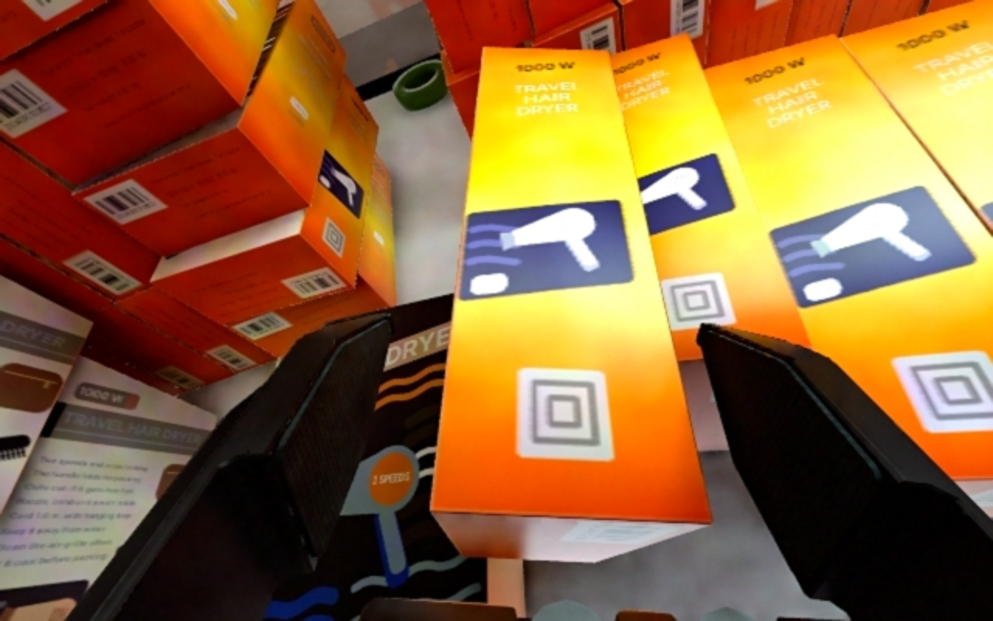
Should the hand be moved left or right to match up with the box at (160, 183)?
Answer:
left
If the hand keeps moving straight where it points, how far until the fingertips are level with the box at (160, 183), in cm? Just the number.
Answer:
13.6
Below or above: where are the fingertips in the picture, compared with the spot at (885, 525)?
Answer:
above
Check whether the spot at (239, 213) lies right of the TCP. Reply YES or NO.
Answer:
NO
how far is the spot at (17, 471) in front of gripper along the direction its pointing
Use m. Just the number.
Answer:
0.046
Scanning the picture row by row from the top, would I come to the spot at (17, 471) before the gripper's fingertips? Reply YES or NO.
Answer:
NO
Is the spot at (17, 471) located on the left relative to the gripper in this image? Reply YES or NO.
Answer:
YES
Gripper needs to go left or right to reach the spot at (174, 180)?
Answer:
left
